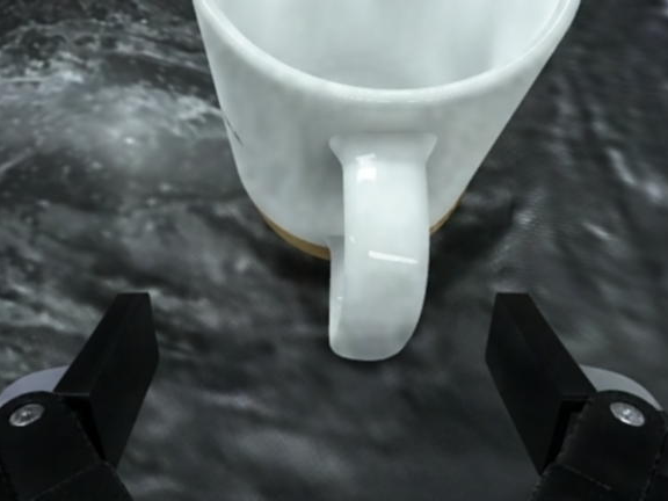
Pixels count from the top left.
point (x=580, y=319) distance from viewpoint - 20.5 cm.
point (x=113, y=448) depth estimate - 10.2 cm.
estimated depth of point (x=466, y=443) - 18.7 cm.
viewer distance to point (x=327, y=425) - 18.8 cm.
